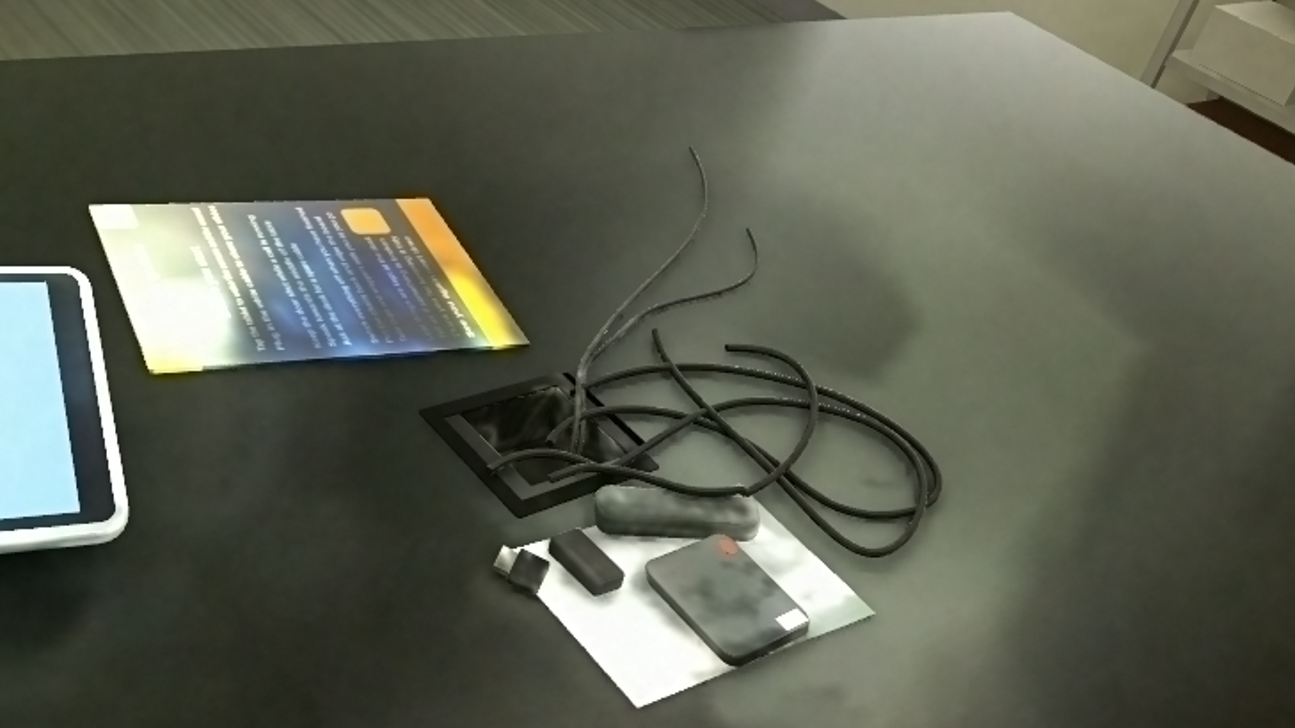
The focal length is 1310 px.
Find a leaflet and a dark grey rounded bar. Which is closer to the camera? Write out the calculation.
Leaflet: at (306, 274), depth ≈ 96.2 cm
Dark grey rounded bar: at (715, 514), depth ≈ 84.3 cm
Comparison: 84.3 < 96.2
Answer: dark grey rounded bar
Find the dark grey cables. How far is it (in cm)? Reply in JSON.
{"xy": [812, 389], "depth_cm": 99.9}
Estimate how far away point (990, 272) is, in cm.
128.0
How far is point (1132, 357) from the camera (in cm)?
121.4
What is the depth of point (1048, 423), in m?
1.08
